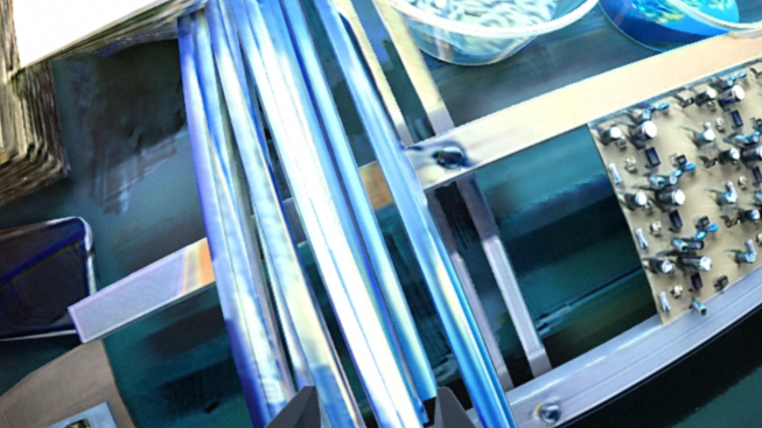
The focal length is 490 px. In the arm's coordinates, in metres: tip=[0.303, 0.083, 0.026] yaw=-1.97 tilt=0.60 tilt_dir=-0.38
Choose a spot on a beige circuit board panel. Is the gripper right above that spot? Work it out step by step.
Beige circuit board panel: at (750, 194)
Spot straight below the gripper: (385, 375)
Gap right in the picture ≈ 0.202 m
Gap up in the picture ≈ 0.084 m
Picture right, in the arm's axes = (cos(yaw), sin(yaw)) = (cos(-1.97), sin(-1.97)) = (-0.389, -0.921)
Picture up, in the arm's axes = (-sin(yaw), cos(yaw)) = (0.921, -0.389)
Move = gap right × picture right + gap up × picture up = 0.202 × (-0.389, -0.921) + 0.084 × (0.921, -0.389) = (-0.001, -0.219) m
Target = tip + move = (0.303, 0.083) + (-0.001, -0.219) = (0.302, -0.136) m
Distance to move = √((-0.001)² + (-0.219)²) = 0.219 m
Lined up (within 0.02 m)? 0.219 ≥ 0.02, so no
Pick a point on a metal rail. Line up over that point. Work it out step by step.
Metal rail: at (592, 372)
Spot straight below the gripper: (385, 375)
Gap right in the picture ≈ 0.099 m
Gap up in the picture ≈ -0.008 m
Picture right, in the arm's axes = (cos(yaw), sin(yaw)) = (cos(-1.97), sin(-1.97)) = (-0.389, -0.921)
Picture up, in the arm's axes = (-sin(yaw), cos(yaw)) = (0.921, -0.389)
Move = gap right × picture right + gap up × picture up = 0.099 × (-0.389, -0.921) + (-0.008) × (0.921, -0.389) = (-0.046, -0.088) m
Target = tip + move = (0.303, 0.083) + (-0.046, -0.088) = (0.257, -0.005) m
Distance to move = √((-0.046)² + (-0.088)²) = 0.099 m
Lined up already (within 0.02 m)? 0.099 ≥ 0.02, so no
